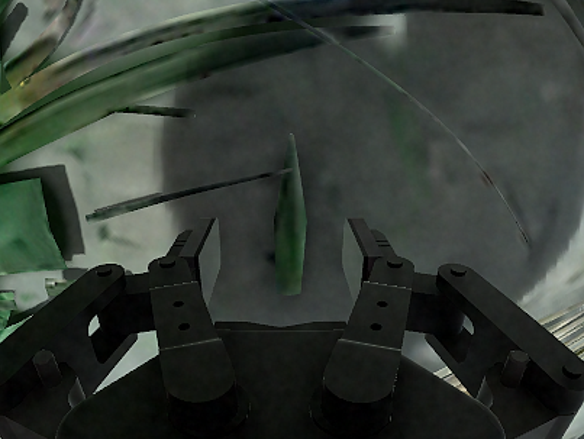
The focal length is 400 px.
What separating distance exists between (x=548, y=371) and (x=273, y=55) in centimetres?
14.9

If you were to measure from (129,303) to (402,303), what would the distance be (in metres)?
0.075

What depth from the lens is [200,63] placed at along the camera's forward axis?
0.517ft

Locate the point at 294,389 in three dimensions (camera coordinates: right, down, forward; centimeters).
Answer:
(0.1, 3.2, 7.0)

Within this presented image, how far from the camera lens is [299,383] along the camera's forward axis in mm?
71

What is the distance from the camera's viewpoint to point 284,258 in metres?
0.186

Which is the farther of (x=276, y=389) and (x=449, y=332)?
(x=449, y=332)

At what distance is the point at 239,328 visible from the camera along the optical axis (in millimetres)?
89

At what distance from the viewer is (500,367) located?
0.081 metres

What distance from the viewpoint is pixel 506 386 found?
0.074 meters

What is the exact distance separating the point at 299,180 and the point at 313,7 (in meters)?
0.075

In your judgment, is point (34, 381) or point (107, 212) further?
point (107, 212)

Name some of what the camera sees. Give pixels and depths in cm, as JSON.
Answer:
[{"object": "flat green strip", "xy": [287, 281], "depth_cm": 19.0}]

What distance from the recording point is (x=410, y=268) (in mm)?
112

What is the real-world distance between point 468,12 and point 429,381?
0.512ft

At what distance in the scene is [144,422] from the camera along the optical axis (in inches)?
2.36

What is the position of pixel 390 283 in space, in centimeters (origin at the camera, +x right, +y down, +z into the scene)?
(2.7, 1.7, 10.5)

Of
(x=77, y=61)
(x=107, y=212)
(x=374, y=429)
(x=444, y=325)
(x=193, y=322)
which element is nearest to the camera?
(x=374, y=429)
